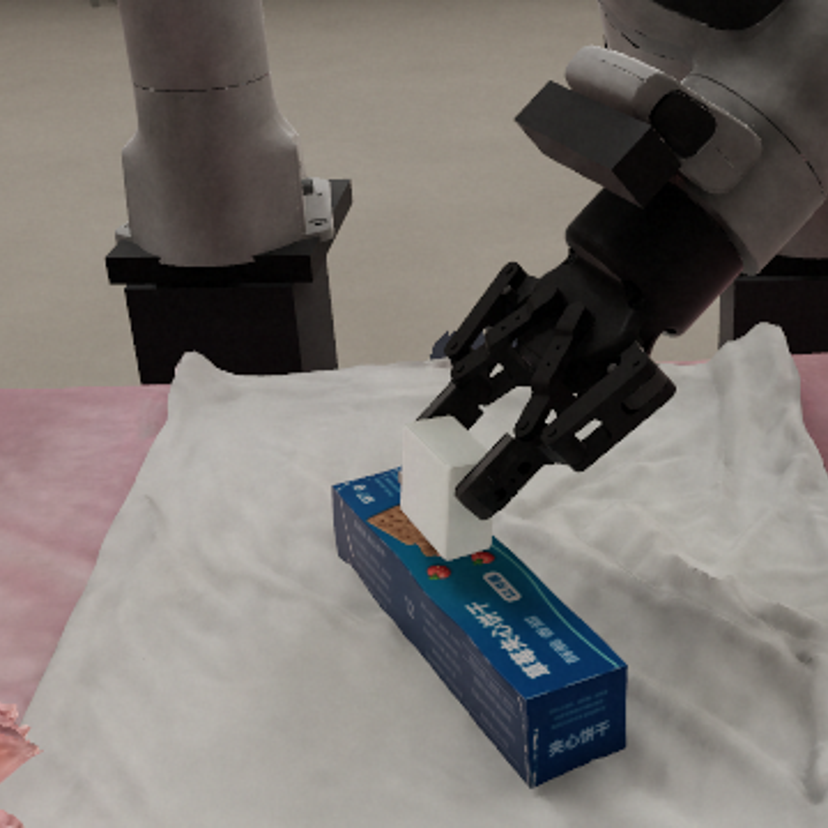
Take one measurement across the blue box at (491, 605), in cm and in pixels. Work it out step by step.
Real size ≈ 6.8 cm
Endpoints: (425, 661), (533, 571)
Apparent size = √((533 − 425)² + (661 − 571)²) = 141 px
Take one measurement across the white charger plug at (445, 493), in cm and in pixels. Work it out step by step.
Real size ≈ 7.0 cm
Endpoints: (437, 416), (452, 558)
Apparent size = √((452 − 437)² + (558 − 416)²) = 143 px
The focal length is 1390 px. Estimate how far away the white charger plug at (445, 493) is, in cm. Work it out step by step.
Depth = focal length × real size / apparent size = 1390 × 7.0 / 143 = 68.0 cm
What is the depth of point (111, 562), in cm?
76.6
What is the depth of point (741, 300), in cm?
112.8
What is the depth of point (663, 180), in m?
0.590
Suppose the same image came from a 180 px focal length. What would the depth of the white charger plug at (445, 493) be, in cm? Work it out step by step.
Depth = focal length × real size / apparent size = 180 × 7.0 / 143 = 8.8 cm
